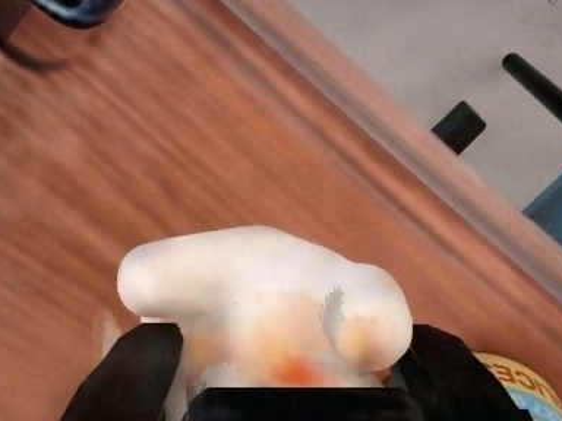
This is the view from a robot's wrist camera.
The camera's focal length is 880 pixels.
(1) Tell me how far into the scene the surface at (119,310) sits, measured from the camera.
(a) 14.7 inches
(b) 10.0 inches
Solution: (b) 10.0 inches
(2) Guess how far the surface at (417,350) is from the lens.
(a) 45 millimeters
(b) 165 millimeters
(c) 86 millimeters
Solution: (b) 165 millimeters
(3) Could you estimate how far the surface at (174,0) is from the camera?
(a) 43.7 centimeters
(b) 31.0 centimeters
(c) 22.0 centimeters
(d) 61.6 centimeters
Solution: (c) 22.0 centimeters
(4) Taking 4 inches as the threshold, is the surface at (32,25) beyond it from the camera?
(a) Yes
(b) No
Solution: (a) Yes
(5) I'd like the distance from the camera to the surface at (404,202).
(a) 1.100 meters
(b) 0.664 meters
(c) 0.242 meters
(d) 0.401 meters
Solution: (c) 0.242 meters
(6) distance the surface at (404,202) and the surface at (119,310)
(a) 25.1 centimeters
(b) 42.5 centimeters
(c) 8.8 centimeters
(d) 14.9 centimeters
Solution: (c) 8.8 centimeters
